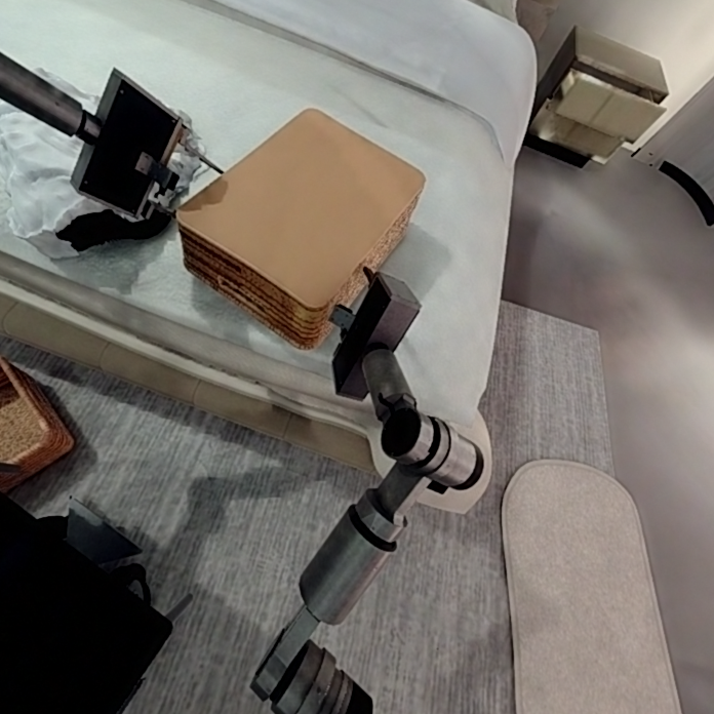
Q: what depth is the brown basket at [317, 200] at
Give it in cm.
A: around 53.5 cm
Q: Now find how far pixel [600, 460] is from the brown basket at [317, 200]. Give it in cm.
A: around 127.2 cm
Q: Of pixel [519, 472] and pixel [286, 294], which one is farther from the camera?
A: pixel [519, 472]
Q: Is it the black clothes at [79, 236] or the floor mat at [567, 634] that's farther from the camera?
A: the floor mat
